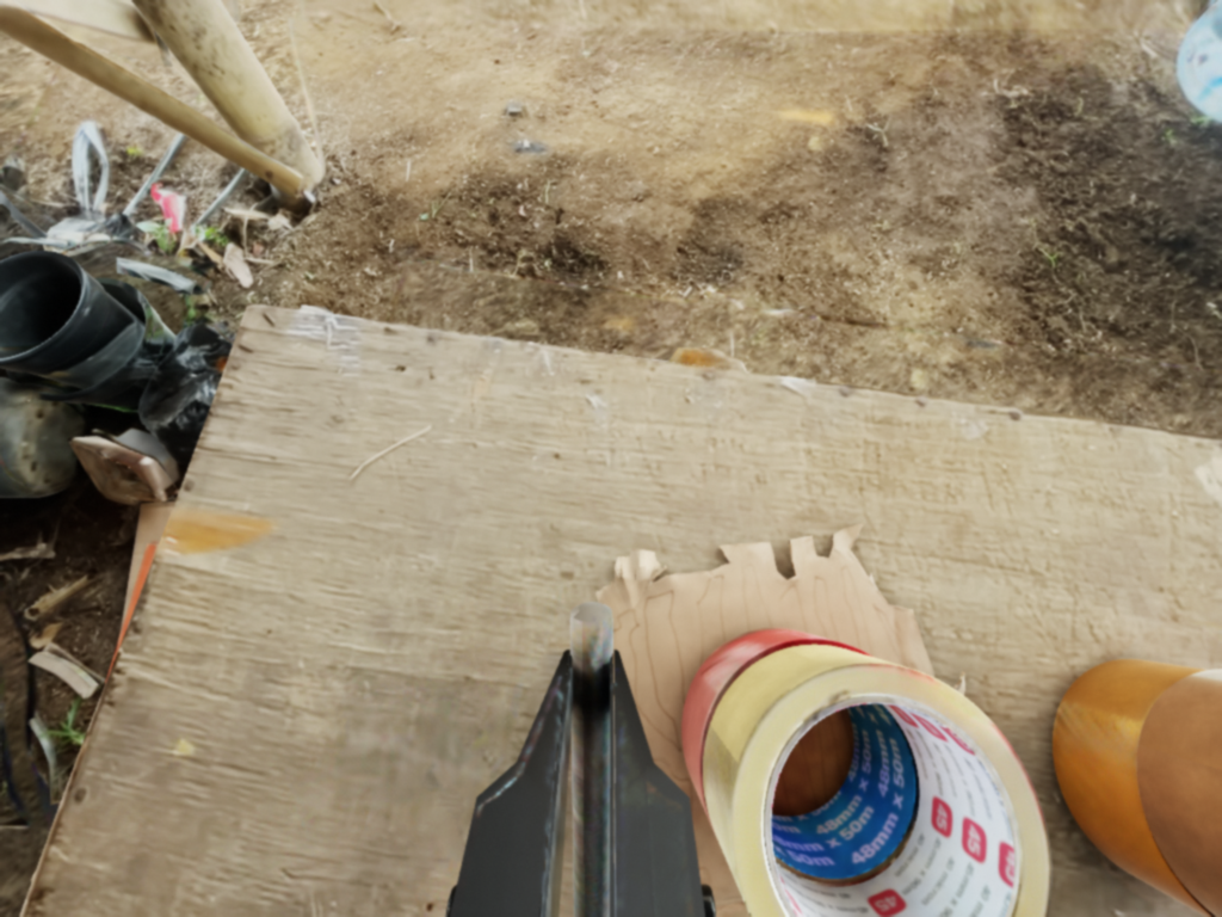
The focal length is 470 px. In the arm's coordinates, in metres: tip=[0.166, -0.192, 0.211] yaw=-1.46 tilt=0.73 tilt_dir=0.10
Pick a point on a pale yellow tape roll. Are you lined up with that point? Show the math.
Pale yellow tape roll: at (976, 787)
Spot straight below the gripper: (600, 606)
Gap right in the picture ~ 0.129 m
Gap up in the picture ~ -0.054 m
Picture right, in the arm's axes = (cos(yaw), sin(yaw)) = (cos(-1.46), sin(-1.46)) = (0.111, -0.994)
Picture up, in the arm's axes = (-sin(yaw), cos(yaw)) = (0.994, 0.111)
Move = gap right * picture right + gap up * picture up = 0.129 * (0.111, -0.994) + (-0.054) * (0.994, 0.111) = (-0.039, -0.134) m
Goal = tip + move = (0.166, -0.192) + (-0.039, -0.134) = (0.127, -0.326) m
Length of the move = sqrt((-0.039)**2 + (-0.134)**2) = 0.140 m
Lined up (within 0.02 m)? 0.140 >= 0.02, so no
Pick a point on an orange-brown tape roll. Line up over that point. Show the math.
Orange-brown tape roll: at (1103, 732)
Spot straight below the gripper: (600, 606)
Gap right in the picture ~ 0.237 m
Gap up in the picture ~ -0.056 m
Picture right, in the arm's axes = (cos(yaw), sin(yaw)) = (cos(-1.46), sin(-1.46)) = (0.111, -0.994)
Picture up, in the arm's axes = (-sin(yaw), cos(yaw)) = (0.994, 0.111)
Move = gap right * picture right + gap up * picture up = 0.237 * (0.111, -0.994) + (-0.056) * (0.994, 0.111) = (-0.029, -0.242) m
Goal = tip + move = (0.166, -0.192) + (-0.029, -0.242) = (0.137, -0.434) m
Length of the move = sqrt((-0.029)**2 + (-0.242)**2) = 0.244 m
Lined up before the move (within 0.02 m)? 0.244 >= 0.02, so no
